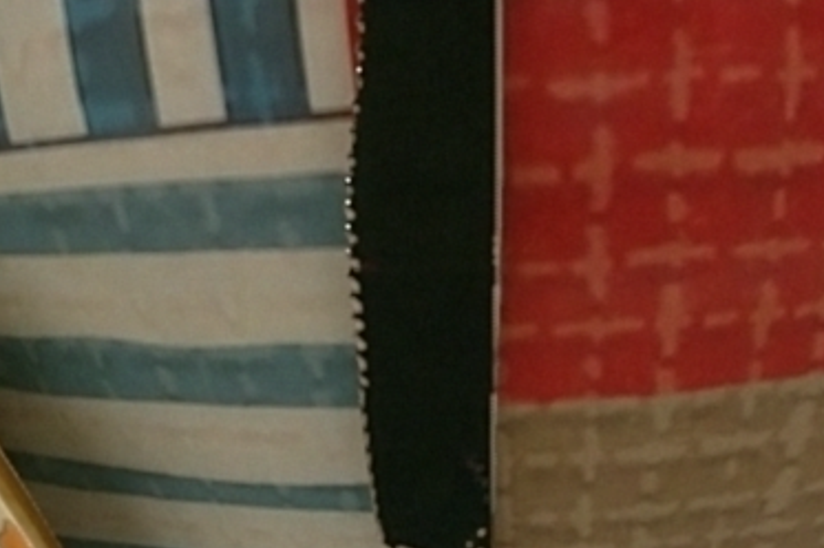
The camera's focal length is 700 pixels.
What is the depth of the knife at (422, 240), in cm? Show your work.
Actual size ≈ 1.9 cm
Edge pixels: (349, 240), (500, 240)
Size in the image = 500 - 349 = 151 px
Distance = focal length · actual size / size in the image = 700 · 1.9 / 151 = 8.8 cm
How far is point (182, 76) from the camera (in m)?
0.080
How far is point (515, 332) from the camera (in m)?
0.095
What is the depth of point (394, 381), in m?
0.094
